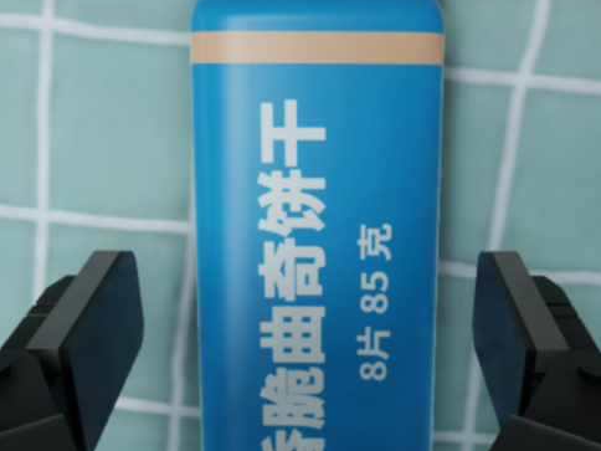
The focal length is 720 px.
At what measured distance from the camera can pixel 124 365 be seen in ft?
0.45

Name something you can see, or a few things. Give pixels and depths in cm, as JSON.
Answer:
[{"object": "biscuit packet", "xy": [282, 106], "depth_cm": 14.4}]

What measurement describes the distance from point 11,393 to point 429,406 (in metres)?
0.09

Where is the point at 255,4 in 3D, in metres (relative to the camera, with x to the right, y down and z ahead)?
(-0.009, -0.043, 0.142)

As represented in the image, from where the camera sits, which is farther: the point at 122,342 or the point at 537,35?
the point at 537,35

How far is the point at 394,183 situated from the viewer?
146 millimetres

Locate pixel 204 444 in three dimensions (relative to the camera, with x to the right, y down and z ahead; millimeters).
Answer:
(-21, 49, 161)

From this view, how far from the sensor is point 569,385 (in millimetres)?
97

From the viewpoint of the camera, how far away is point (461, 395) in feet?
0.62

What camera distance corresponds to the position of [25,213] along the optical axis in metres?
0.19

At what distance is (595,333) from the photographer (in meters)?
0.18

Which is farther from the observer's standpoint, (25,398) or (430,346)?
(430,346)

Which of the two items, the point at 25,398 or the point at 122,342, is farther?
the point at 122,342

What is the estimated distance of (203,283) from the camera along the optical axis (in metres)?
0.15

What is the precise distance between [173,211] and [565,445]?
128 mm

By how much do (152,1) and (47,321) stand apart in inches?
3.59

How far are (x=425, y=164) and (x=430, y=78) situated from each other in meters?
0.02

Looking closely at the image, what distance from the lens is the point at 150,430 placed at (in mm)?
197
